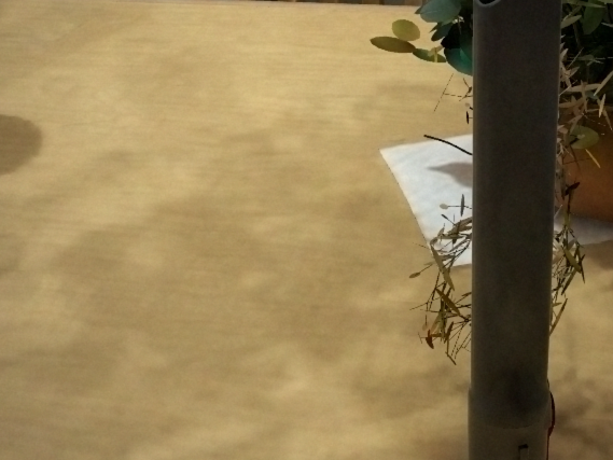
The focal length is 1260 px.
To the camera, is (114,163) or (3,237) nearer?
(3,237)

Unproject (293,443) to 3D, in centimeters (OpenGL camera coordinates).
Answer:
(-0.6, -9.9, -58.7)

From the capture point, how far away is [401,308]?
0.670 metres

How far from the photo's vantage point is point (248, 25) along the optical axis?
100.5 centimetres

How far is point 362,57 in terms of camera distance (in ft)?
3.084

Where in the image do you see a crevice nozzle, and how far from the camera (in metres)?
[516,367], 0.512 metres

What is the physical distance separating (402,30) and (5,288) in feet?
0.875

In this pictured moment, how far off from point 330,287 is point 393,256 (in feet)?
0.147

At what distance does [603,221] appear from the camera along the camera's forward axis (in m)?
0.718

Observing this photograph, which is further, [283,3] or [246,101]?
[283,3]

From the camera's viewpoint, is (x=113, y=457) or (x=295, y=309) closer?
(x=113, y=457)

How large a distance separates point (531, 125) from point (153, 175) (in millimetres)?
399

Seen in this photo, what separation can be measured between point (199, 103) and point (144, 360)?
0.951 feet

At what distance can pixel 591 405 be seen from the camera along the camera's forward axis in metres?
0.594

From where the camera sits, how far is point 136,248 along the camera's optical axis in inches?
29.07

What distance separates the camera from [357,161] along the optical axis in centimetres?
80.8

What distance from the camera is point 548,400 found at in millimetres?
524

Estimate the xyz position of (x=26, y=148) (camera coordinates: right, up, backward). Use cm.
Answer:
(-18.9, 5.5, -85.3)
